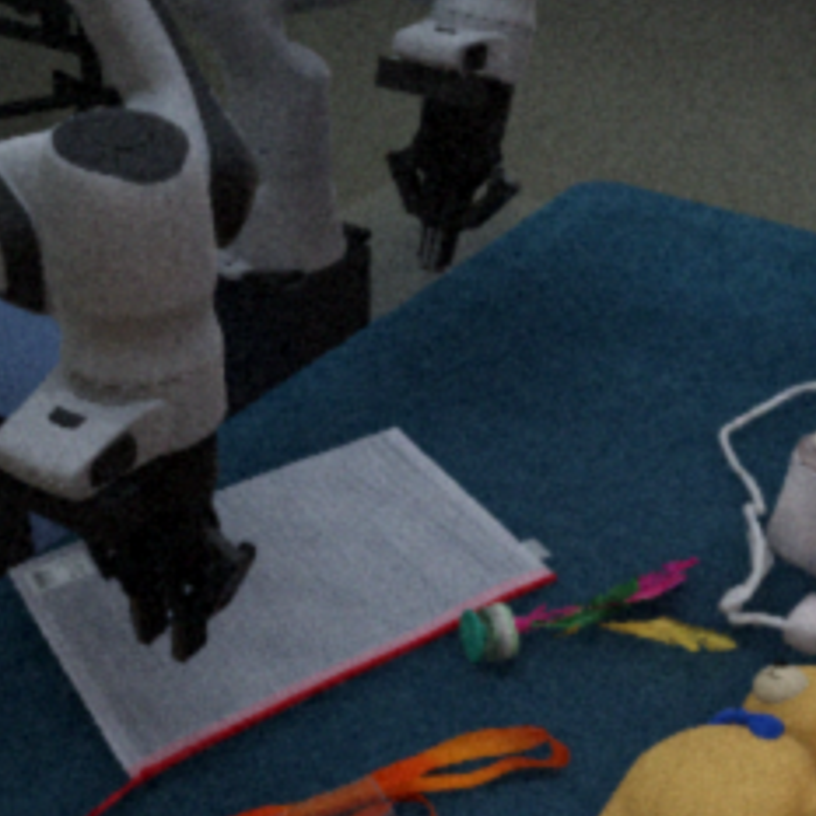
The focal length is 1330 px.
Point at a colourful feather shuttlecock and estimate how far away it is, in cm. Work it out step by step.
Pixel: (502, 628)
Endpoints: (463, 639), (661, 593)
Size in pixels = sqrt((661 - 463)^2 + (639 - 593)^2) = 203 px
Real size: about 15.8 cm
Distance = focal length * real size / size in pixels = 1330 * 15.8 / 203 = 103.5 cm
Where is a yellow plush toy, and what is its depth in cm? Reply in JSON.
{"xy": [751, 803], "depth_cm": 74.4}
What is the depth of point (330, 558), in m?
1.048
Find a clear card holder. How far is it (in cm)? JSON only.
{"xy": [362, 810], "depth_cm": 83.7}
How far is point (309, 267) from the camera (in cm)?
148.0
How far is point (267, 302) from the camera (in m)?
1.476
